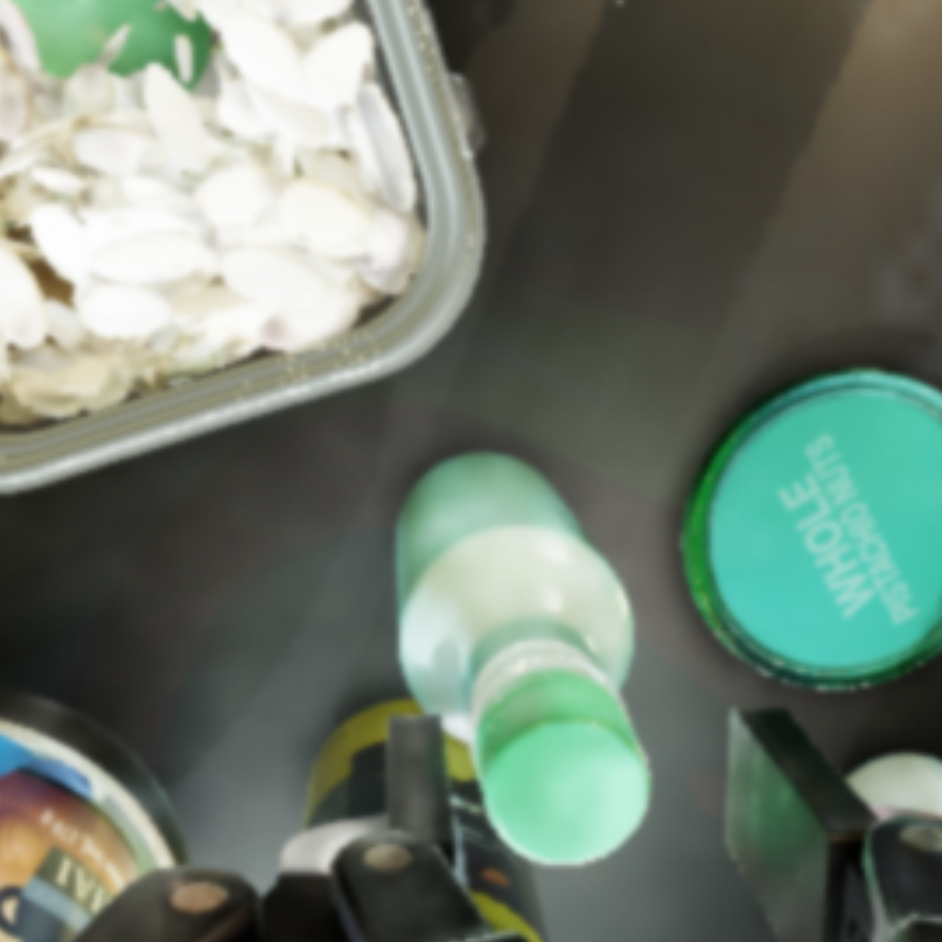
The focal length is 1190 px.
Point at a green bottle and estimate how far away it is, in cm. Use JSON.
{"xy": [506, 569], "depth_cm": 22.7}
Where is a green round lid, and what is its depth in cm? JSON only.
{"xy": [842, 565], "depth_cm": 33.8}
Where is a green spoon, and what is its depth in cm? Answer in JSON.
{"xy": [61, 22], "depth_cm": 26.3}
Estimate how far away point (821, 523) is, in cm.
33.4
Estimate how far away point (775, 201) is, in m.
0.318
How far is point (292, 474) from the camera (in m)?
0.327
